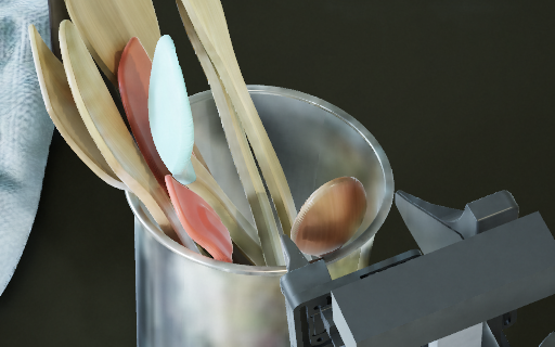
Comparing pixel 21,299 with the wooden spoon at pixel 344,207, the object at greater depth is pixel 21,299.
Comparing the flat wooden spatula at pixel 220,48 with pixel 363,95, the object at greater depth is pixel 363,95.
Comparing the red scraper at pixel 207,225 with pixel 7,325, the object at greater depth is pixel 7,325.
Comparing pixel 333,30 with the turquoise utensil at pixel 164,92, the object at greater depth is pixel 333,30.
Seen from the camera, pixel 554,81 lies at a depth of 130 cm.
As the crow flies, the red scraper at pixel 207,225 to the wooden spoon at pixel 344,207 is 7 cm.
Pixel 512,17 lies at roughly 134 cm from the camera.
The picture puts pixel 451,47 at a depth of 132 cm.
